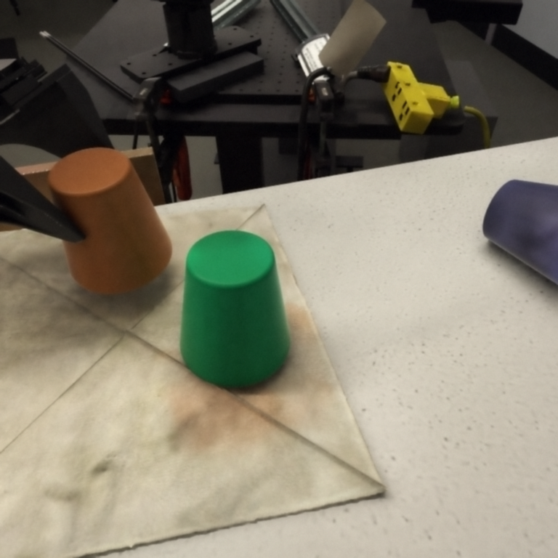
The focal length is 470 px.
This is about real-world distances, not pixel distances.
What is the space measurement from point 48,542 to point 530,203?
38.6 centimetres

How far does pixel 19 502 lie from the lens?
0.873 feet

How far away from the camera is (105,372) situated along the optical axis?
0.324 metres

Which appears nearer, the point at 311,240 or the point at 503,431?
the point at 503,431

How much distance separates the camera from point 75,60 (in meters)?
0.726

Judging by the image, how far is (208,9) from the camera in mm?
611

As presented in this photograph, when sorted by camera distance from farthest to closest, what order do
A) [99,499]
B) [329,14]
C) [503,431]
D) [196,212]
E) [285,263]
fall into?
[329,14], [196,212], [285,263], [503,431], [99,499]

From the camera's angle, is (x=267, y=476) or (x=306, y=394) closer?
(x=267, y=476)

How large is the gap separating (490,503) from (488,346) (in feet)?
0.360

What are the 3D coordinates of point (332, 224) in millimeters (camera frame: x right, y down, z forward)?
(49, -49, 428)

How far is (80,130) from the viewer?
0.327 metres

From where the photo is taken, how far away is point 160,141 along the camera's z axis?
7.092 ft

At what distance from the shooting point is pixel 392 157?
6.683ft

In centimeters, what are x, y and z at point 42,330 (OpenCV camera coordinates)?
(-17.5, 3.9, 34.8)

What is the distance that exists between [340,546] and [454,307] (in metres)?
0.192

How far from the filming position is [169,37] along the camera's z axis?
0.633 m

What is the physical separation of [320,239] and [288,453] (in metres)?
0.195
